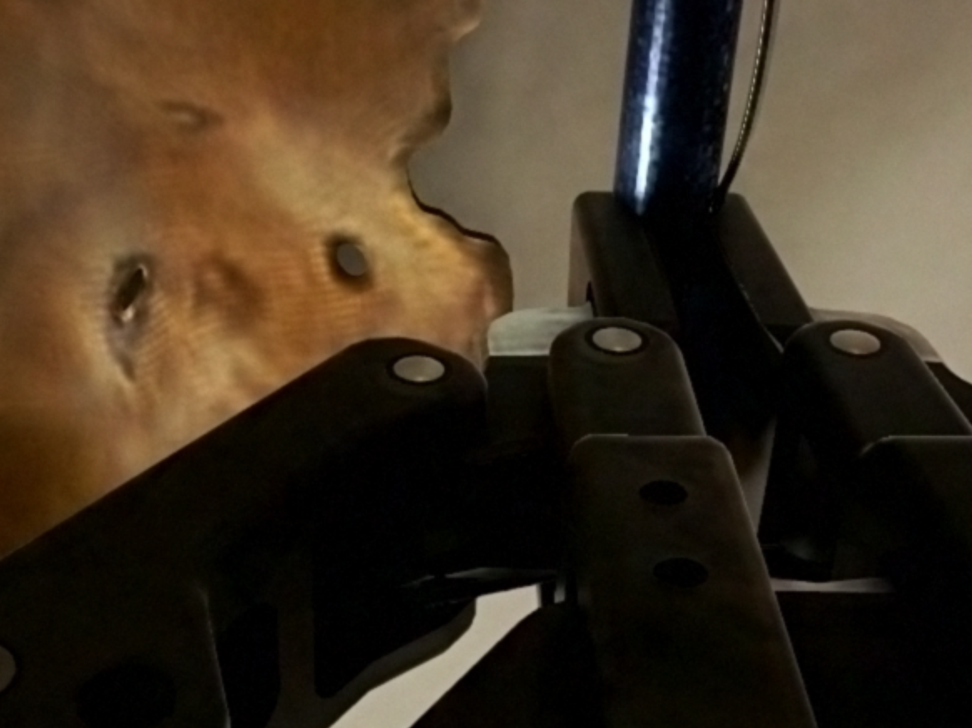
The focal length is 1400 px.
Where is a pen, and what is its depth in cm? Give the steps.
Position in the image: (687, 154)
Edges: (624, 69), (766, 86)
Apparent size = √((766 − 624)² + (86 − 69)²) = 143 px
True size ≈ 1.5 cm
Distance = focal length × true size ÷ apparent size = 1400 × 1.5 ÷ 143 = 14.7 cm
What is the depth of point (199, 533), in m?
0.10
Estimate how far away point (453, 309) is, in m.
0.22
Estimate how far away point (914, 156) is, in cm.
26.2
